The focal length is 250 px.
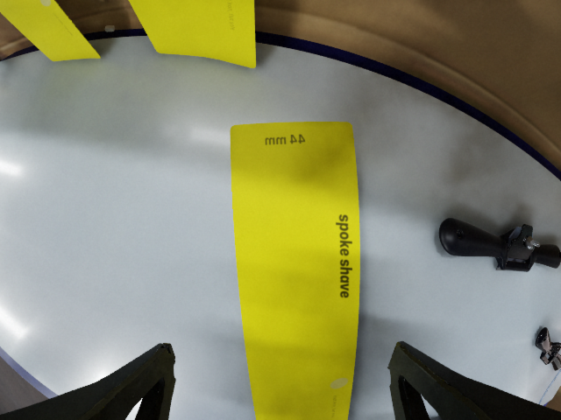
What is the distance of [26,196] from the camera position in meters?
0.139

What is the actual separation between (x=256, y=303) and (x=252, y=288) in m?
0.010

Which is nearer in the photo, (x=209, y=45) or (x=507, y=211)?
(x=209, y=45)

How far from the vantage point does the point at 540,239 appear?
15.5 centimetres

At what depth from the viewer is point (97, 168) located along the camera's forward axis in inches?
5.56

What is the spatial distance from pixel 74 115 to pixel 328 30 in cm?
19.9

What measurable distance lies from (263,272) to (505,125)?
0.793 feet

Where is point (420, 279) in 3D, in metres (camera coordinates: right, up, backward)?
(0.098, -0.049, -0.151)

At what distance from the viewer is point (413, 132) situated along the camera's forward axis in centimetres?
14.6

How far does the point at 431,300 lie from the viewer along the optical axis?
152mm

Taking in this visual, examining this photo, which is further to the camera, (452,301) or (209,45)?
(452,301)

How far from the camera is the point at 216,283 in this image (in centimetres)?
14.7

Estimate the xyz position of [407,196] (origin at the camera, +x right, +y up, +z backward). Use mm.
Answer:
(82, 9, -148)

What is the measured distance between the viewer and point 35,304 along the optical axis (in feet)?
0.472

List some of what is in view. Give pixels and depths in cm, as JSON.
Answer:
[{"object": "black spokeshave", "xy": [523, 249], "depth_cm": 14.1}, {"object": "yellow card", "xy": [291, 185], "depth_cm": 14.5}]

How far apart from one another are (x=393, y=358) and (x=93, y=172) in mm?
207

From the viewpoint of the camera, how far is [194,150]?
0.143m
